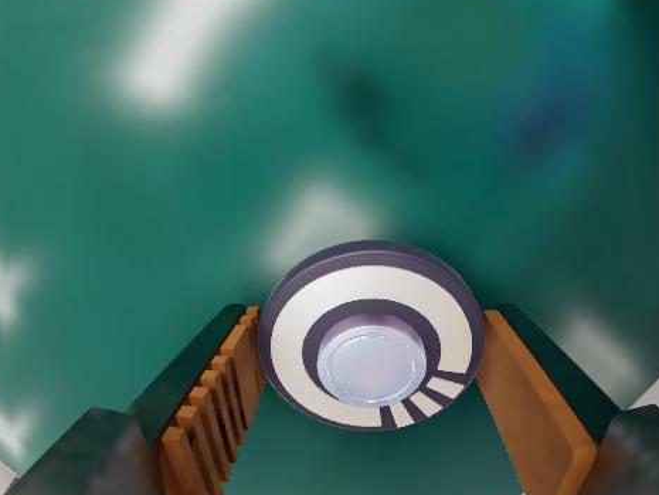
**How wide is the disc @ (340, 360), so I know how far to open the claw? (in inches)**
1.6 inches.

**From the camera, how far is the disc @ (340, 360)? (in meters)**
0.062 meters.

